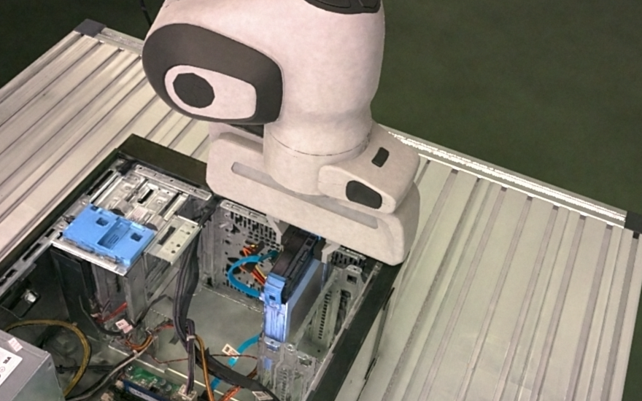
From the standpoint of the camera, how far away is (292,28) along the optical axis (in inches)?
20.77

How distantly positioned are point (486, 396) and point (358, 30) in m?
0.542

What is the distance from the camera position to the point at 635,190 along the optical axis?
236.3 cm

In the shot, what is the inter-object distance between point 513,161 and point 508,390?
1.578 m

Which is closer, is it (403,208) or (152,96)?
(403,208)

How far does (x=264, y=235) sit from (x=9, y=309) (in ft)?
0.908

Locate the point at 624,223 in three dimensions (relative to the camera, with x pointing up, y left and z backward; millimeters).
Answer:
(-34, -447, -1126)

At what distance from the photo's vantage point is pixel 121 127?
1.172 metres

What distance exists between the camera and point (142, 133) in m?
1.166

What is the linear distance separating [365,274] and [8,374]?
357 mm

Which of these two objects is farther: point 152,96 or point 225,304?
point 152,96

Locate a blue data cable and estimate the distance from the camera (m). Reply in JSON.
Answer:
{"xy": [259, 259], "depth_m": 0.771}

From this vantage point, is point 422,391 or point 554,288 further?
point 554,288

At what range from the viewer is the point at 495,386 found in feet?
3.005

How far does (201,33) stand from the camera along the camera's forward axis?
541 millimetres

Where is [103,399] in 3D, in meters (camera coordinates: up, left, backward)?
(-0.214, 0.234, -0.823)

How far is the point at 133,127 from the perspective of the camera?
1.173 meters

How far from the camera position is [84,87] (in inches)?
48.41
